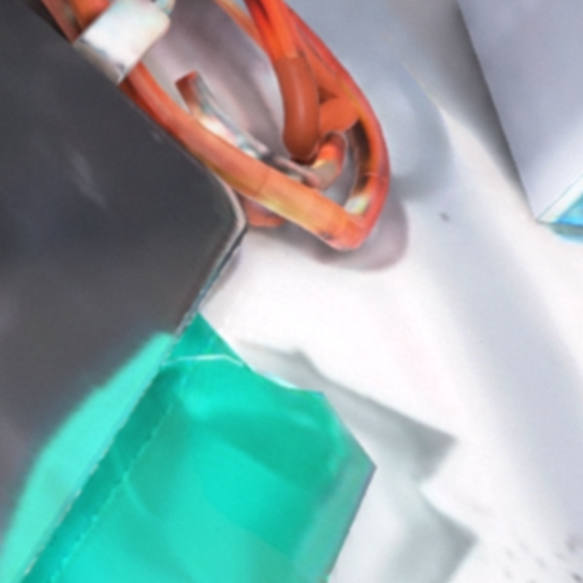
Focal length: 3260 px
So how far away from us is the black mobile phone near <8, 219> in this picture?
I'd estimate 0.486 m.
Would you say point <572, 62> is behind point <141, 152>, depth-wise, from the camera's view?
yes
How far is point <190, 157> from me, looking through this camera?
I'd estimate 0.535 m.
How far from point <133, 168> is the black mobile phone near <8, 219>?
The distance is about 0.040 m.
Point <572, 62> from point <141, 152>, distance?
Around 0.126 m.
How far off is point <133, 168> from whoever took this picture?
Roughly 0.521 m.
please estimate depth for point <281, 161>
0.557 m.
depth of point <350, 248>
Looks like 0.568 m.
